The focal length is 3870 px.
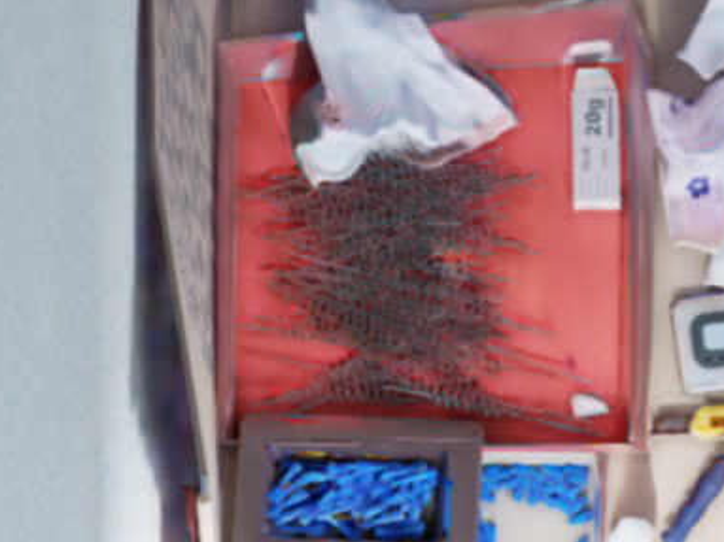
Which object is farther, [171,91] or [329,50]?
[329,50]

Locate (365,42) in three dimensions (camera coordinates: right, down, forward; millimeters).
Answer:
(3, -187, 3157)

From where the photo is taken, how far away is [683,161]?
3089 millimetres

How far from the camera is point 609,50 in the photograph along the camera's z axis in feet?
10.393

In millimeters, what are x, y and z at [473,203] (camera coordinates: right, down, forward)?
(91, -55, 3148)

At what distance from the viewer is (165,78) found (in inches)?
111.32

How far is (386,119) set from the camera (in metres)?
3.119

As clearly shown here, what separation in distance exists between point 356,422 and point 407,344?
3.41 inches

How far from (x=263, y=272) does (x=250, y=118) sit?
13.3cm

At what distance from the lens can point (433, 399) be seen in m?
3.106

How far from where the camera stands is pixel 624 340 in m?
3.106

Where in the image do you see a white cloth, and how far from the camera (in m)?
(382, 95), 3.138 m

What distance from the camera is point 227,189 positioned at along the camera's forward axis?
3147 mm

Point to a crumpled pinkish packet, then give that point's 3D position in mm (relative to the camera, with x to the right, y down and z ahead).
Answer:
[702,167], at (273, -83, 3098)

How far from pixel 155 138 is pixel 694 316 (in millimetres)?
559

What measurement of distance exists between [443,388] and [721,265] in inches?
9.61

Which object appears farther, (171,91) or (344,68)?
(344,68)

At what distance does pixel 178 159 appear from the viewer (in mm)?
2898
